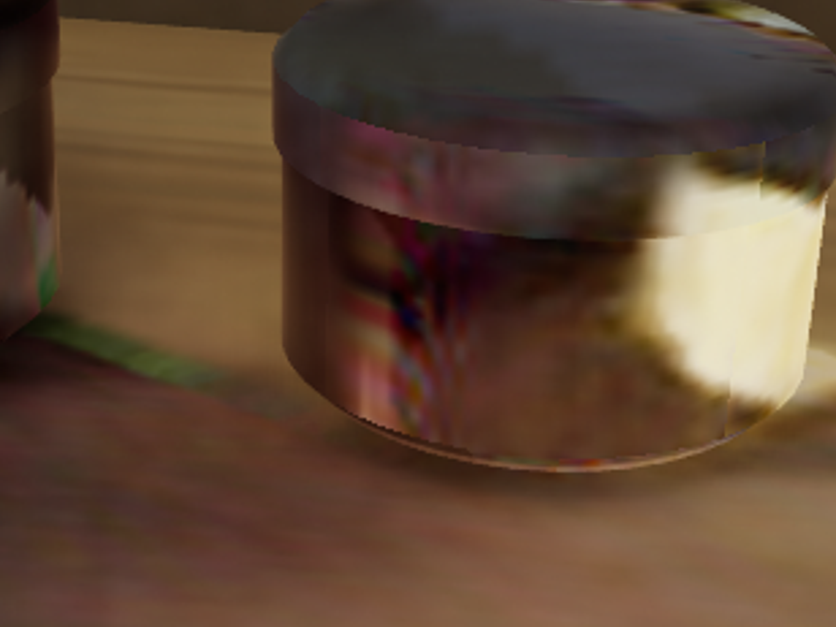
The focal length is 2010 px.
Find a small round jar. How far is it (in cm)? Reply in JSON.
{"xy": [587, 156], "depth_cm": 18.2}
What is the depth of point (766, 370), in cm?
20.3
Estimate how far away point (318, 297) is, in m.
0.204
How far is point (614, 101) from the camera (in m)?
0.190
